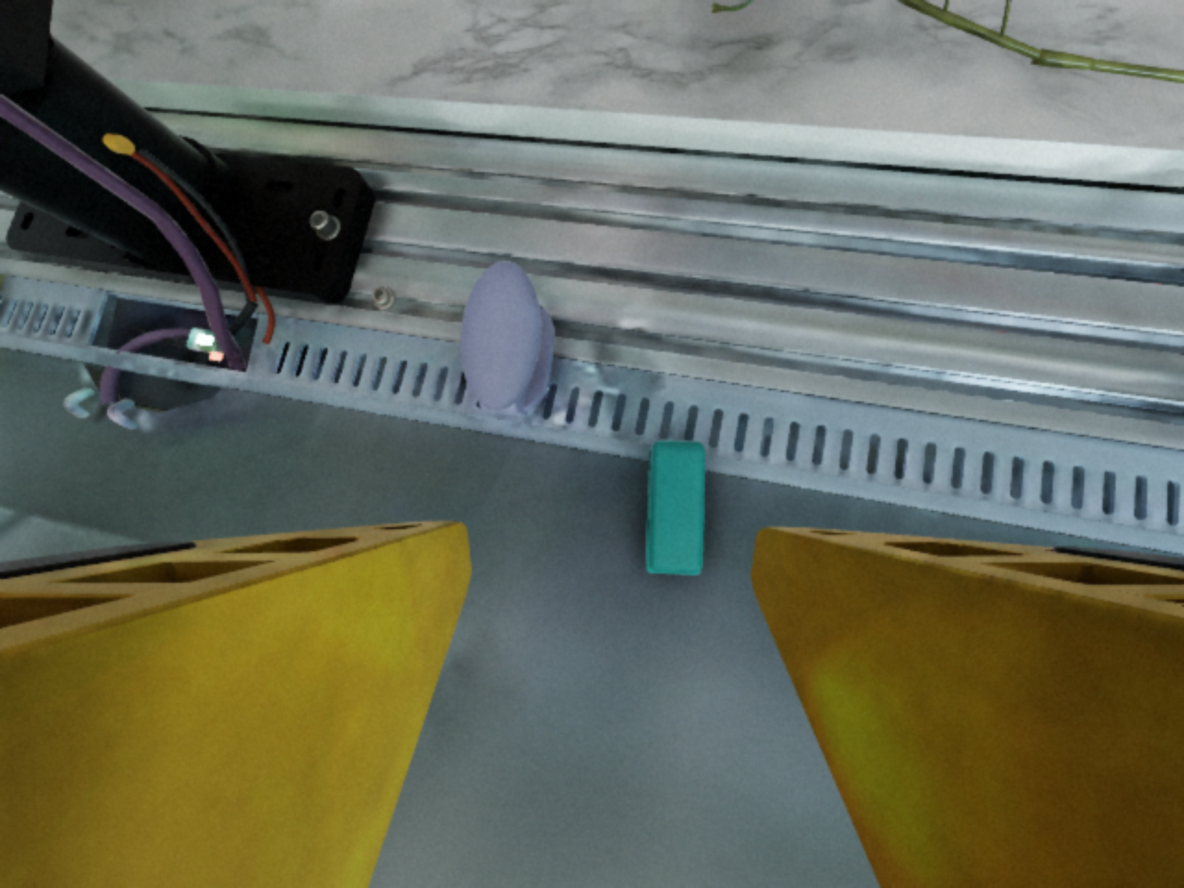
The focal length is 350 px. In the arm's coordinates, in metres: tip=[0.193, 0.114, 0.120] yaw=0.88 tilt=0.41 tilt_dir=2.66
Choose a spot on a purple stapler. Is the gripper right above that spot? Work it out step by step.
Purple stapler: pixel (520, 357)
Going straight down, the gripper lands at: (618, 518)
Offset right in the picture ≈ -0.037 m
Offset up in the picture ≈ 0.063 m
Picture right, in the arm's axes = (cos(yaw), sin(yaw)) = (cos(0.88), sin(0.88)) = (0.637, 0.771)
Picture up, in the arm's axes = (-sin(yaw), cos(yaw)) = (-0.771, 0.637)
Move = offset right * picture right + offset up * picture up = -0.037 * (0.637, 0.771) + 0.063 * (-0.771, 0.637) = (-0.072, 0.012) m
Goal = tip + move = (0.193, 0.114) + (-0.072, 0.012) = (0.121, 0.126) m
Distance to move = sqrt((-0.072)^2 + 0.012^2) = 0.073 m
Lined up (within 0.02 m)? 0.073 >= 0.02, so no
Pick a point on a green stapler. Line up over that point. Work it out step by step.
Green stapler: pixel (663, 555)
Going straight down, the gripper lands at: (618, 518)
Offset right in the picture ≈ 0.017 m
Offset up in the picture ≈ -0.012 m
Picture right, in the arm's axes = (cos(yaw), sin(yaw)) = (cos(0.88), sin(0.88)) = (0.637, 0.771)
Picture up, in the arm's axes = (-sin(yaw), cos(yaw)) = (-0.771, 0.637)
Move = offset right * picture right + offset up * picture up = 0.017 * (0.637, 0.771) + (-0.012) * (-0.771, 0.637) = (0.020, 0.005) m
Goal = tip + move = (0.193, 0.114) + (0.020, 0.005) = (0.213, 0.119) m
Distance to move = sqrt(0.020^2 + 0.005^2) = 0.021 m
Lined up before moving (within 0.02 m)? 0.021 >= 0.02, so no
